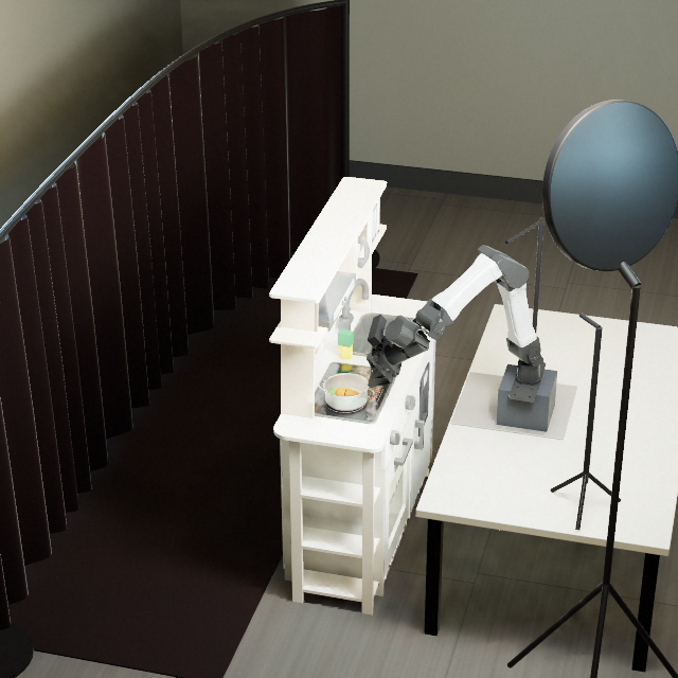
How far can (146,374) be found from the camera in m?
5.26

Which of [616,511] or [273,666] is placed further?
[273,666]

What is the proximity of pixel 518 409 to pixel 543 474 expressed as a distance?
22.5cm

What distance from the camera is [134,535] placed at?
4714 millimetres

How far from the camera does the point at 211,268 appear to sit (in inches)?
227.72

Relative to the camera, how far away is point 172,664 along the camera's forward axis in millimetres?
4231

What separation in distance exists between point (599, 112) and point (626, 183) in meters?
0.17

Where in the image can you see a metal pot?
(342, 382)

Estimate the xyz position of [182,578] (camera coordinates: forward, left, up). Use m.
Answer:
(4.539, 0.440, -0.675)

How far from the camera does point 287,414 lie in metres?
4.26

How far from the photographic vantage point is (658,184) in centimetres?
347.1

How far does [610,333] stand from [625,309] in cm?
104.0

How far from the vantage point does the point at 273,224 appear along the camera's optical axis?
5976 millimetres

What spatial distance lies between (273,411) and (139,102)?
3.587ft

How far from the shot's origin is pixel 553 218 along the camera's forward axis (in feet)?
10.96

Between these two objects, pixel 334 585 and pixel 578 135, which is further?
pixel 334 585

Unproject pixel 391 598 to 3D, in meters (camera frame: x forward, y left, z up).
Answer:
(4.474, -0.145, -0.718)

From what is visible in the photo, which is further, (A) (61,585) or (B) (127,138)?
(B) (127,138)
